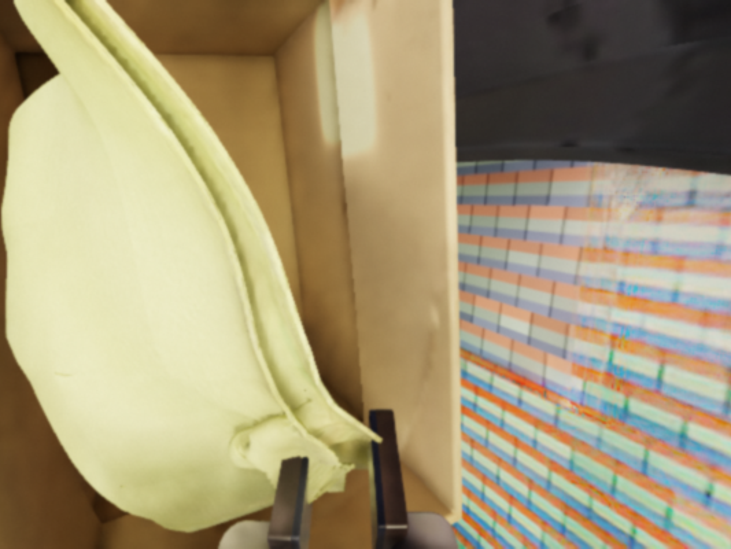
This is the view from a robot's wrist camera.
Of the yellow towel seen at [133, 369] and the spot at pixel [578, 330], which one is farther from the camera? The more distant is the spot at pixel [578, 330].
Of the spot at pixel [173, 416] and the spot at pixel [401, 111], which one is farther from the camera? The more distant is the spot at pixel [401, 111].
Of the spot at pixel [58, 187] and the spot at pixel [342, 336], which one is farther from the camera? The more distant is the spot at pixel [342, 336].
